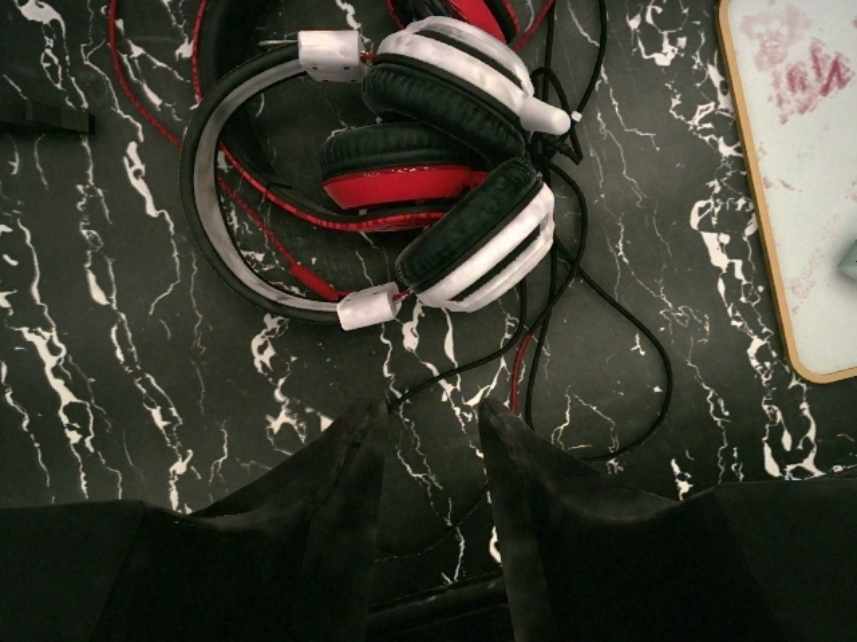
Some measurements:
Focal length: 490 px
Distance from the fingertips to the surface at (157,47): 33.5 centimetres.
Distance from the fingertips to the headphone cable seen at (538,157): 23.2 centimetres.
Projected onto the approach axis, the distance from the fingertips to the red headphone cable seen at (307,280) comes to 17.3 centimetres.
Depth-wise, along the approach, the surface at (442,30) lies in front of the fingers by 19.0 centimetres.
